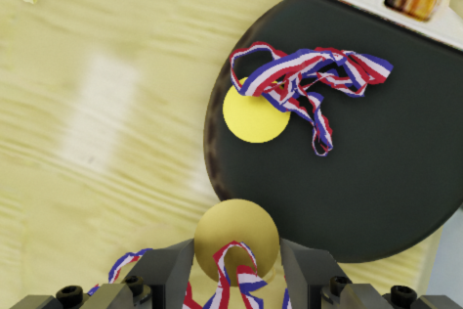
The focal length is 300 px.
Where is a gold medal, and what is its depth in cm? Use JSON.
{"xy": [257, 230], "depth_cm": 13.5}
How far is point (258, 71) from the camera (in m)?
0.139
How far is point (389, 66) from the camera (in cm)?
15.9
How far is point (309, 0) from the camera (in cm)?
17.6
